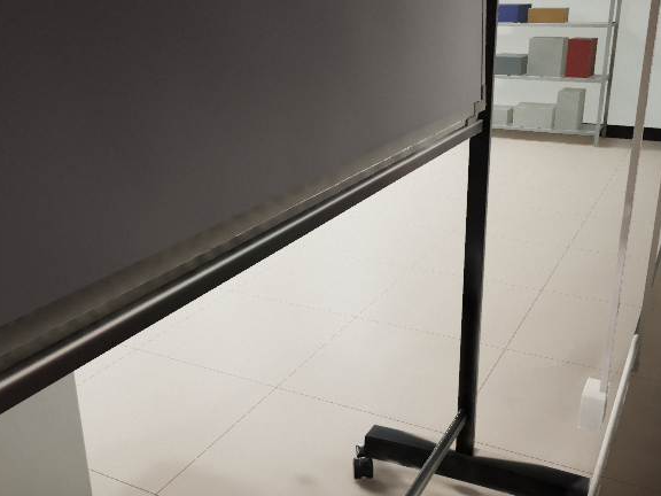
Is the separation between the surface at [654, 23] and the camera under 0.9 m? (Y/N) N
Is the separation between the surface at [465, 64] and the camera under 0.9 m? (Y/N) N
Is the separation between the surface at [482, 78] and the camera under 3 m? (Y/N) Y
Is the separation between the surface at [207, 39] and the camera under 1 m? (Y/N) Y
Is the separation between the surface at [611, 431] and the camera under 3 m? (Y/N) Y
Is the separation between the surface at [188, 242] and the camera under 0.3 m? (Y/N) N
